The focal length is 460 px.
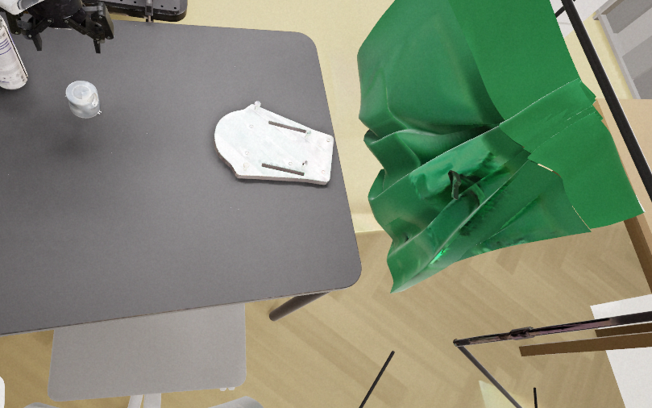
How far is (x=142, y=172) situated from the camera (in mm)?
963

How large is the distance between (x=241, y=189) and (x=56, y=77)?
0.455 meters

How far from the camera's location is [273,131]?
1076 mm

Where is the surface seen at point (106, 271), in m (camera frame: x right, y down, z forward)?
(-0.423, 0.129, 0.874)

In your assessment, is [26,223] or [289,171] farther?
[289,171]

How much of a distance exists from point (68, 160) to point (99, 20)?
318 millimetres

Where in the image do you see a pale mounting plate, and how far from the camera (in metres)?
(246,151), 1.033 metres

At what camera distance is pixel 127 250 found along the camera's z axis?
35.42 inches

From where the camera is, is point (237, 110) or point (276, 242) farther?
point (237, 110)

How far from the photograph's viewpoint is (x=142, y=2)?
3.566 feet

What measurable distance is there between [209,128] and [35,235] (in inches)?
16.21

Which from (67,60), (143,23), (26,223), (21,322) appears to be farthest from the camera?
(143,23)

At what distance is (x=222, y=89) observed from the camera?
1.095 metres

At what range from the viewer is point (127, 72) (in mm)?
1031

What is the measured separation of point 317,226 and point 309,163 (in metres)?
0.151

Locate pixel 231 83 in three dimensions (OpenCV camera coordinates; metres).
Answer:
(-0.230, -0.289, 1.108)

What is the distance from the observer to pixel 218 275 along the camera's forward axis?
0.939m

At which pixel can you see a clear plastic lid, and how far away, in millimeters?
(83, 107), 929 millimeters

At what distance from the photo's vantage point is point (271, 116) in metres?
1.088
